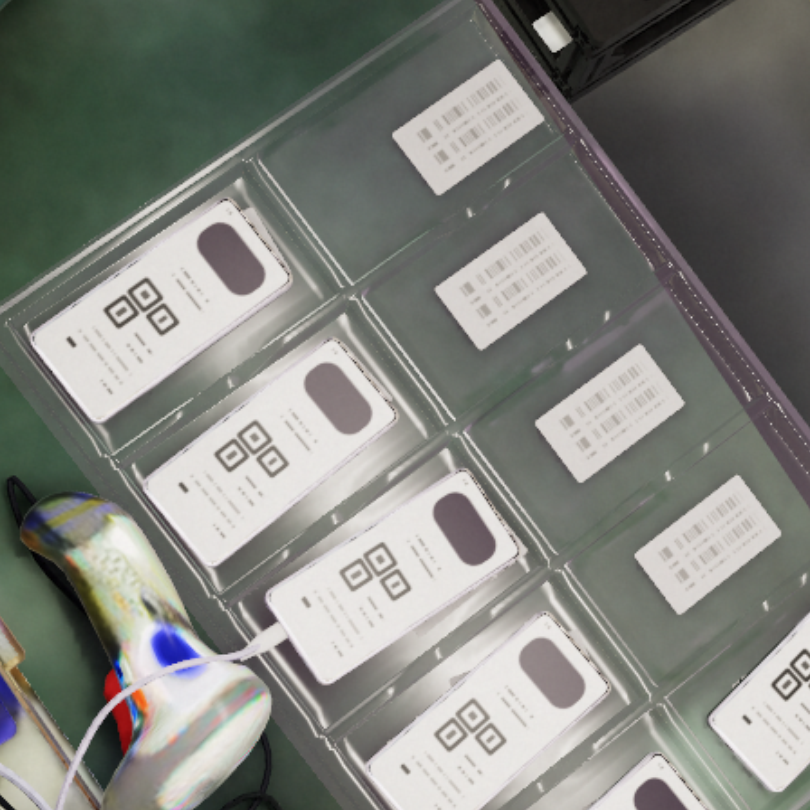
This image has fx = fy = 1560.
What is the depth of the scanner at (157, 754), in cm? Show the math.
Real size ≈ 10.3 cm
Edges: (101, 803), (253, 672)
Size in the image = √((253 − 101)² + (803 − 672)²) = 201 px
Depth = focal length × real size ÷ size in the image = 1560 × 10.3 ÷ 201 = 79.9 cm
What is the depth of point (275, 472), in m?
0.872
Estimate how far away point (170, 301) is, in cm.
86.9
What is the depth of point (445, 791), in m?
0.876
